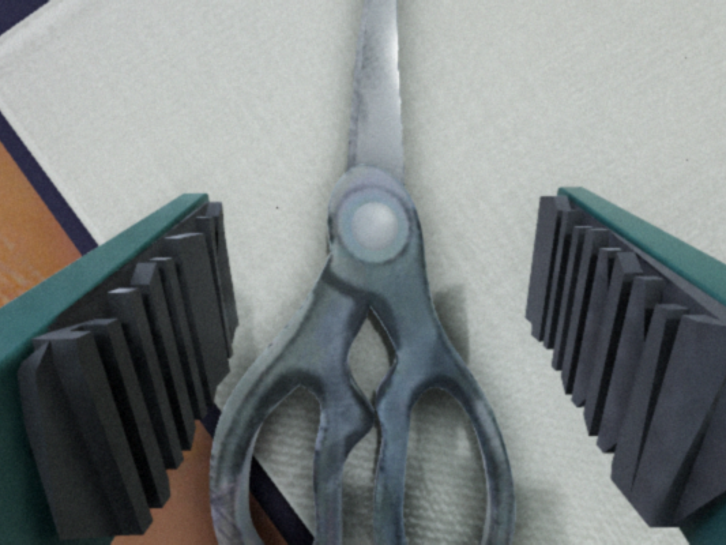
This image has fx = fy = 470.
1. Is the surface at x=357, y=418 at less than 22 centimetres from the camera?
Yep
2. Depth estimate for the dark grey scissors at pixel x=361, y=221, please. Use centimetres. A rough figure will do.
Maybe 12 centimetres.
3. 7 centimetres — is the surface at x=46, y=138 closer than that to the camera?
Nope
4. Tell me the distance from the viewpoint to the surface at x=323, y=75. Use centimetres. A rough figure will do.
Depth: 13 centimetres.
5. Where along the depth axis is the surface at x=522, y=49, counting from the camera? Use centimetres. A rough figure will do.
That's 13 centimetres.
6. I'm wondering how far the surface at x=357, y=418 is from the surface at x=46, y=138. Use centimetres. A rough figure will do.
About 11 centimetres.
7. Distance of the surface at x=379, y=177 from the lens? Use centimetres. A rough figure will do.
The depth is 12 centimetres.
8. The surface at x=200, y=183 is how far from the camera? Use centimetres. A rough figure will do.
It's roughly 13 centimetres from the lens.
